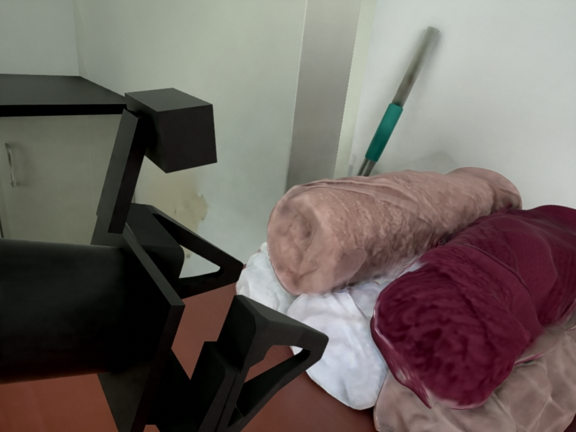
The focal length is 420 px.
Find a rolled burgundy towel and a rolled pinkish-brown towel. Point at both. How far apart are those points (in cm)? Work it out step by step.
Rolled burgundy towel: pixel (487, 304), depth ≈ 28.8 cm
Rolled pinkish-brown towel: pixel (386, 214), depth ≈ 41.6 cm
Offset in the image plane ≈ 7.4 cm
Depth offset = 41.6 - 28.8 = 12.8 cm
Distance = sqrt(offset in the image plane^2 + depth offset^2) = sqrt(7.4^2 + 12.8^2) = 14.8 cm
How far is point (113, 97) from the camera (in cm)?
131.8
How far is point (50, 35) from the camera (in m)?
1.590
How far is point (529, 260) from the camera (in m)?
0.352
